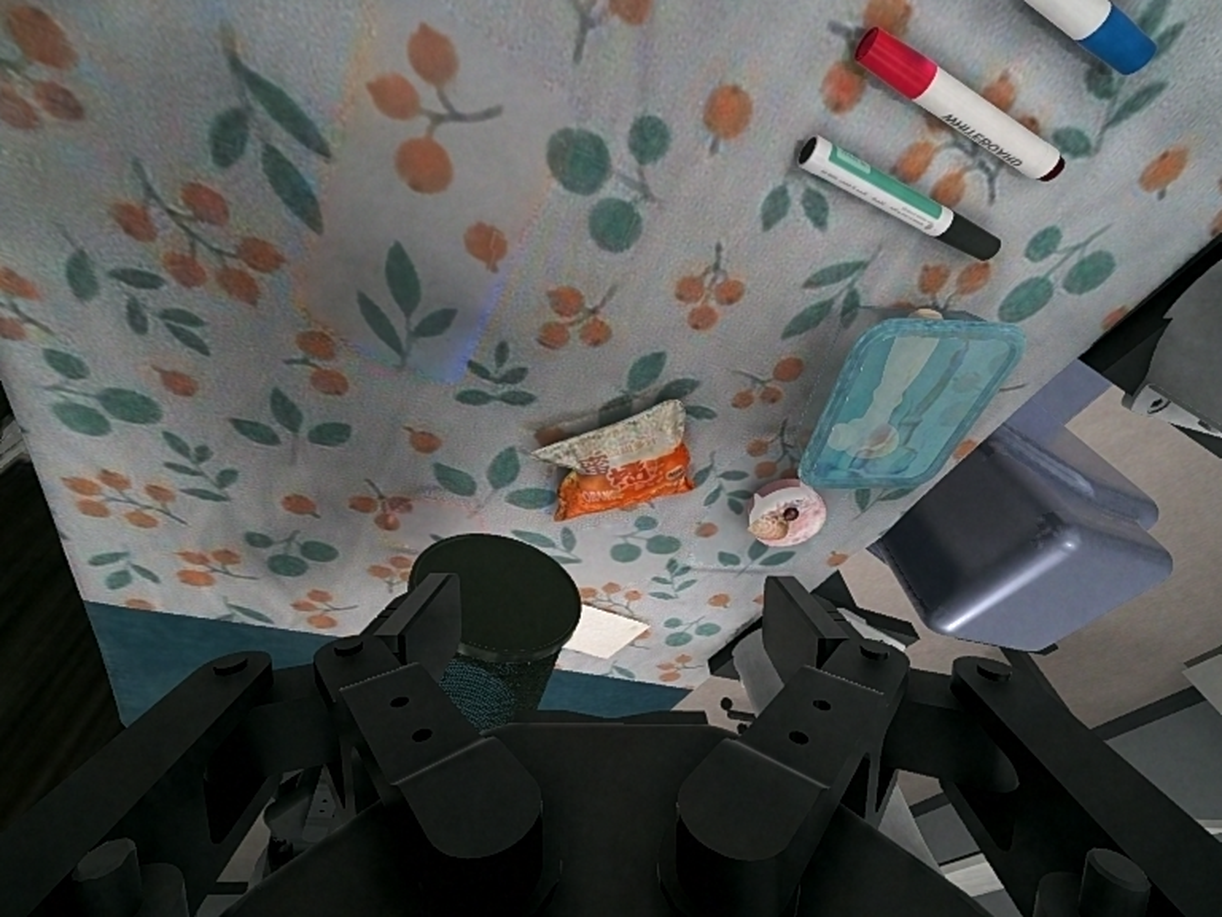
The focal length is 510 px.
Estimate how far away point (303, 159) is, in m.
0.270
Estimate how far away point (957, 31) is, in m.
0.256
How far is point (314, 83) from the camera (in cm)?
24.9
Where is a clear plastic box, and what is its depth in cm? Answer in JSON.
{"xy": [821, 390], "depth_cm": 37.4}
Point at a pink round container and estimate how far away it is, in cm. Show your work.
Location: (769, 510)
Edges: (747, 512), (825, 512)
Span in the image = 825 - 747 = 78 px
Real span ~ 6.6 cm
Depth = focal length * real span / span in the image = 510 * 6.6 / 78 = 43.2 cm
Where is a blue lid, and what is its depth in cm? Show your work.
Location: (875, 409)
Edges: (838, 488), (960, 320)
Span in the image = sqrt((960 - 838)**2 + (488 - 320)**2) = 208 px
Real span ~ 14.2 cm
Depth = focal length * real span / span in the image = 510 * 14.2 / 208 = 34.8 cm
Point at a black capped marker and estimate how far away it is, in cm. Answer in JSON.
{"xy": [817, 155], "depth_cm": 27.3}
